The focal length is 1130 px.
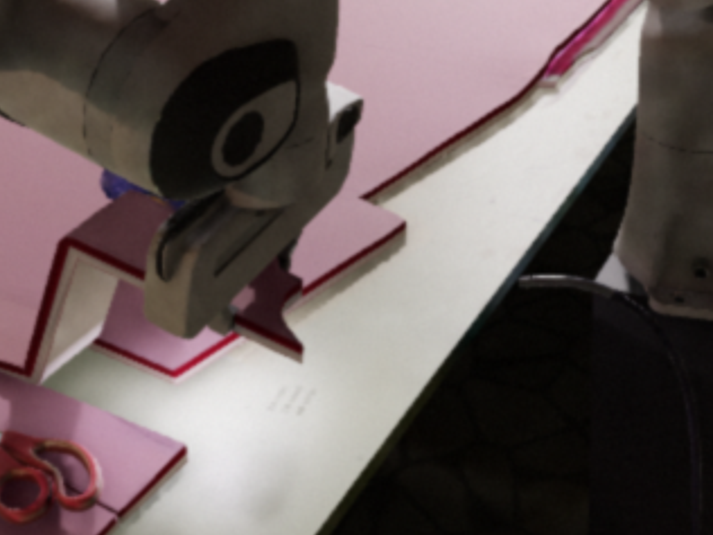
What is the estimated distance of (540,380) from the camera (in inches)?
88.45

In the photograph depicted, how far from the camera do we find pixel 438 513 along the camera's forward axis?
2000mm

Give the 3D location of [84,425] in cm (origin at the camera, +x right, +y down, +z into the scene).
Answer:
(-22.3, 12.9, 92.1)

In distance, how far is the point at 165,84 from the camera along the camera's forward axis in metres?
0.552

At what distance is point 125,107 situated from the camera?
1.833 ft

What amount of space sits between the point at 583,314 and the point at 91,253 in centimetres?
171.6

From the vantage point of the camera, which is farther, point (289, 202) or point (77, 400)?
point (77, 400)

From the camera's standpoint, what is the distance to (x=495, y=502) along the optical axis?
6.592 ft

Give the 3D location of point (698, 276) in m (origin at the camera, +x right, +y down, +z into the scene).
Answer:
(0.288, 0.007, 0.967)

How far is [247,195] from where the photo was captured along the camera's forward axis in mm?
688

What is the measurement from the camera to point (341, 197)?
117.9 centimetres

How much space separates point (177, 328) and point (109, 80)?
19.0cm

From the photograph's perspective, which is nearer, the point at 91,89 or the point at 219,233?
the point at 91,89

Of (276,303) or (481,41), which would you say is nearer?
(276,303)

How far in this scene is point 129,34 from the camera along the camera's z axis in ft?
1.860

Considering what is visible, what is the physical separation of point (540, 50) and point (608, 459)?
52.7 cm

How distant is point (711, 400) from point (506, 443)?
1.094m
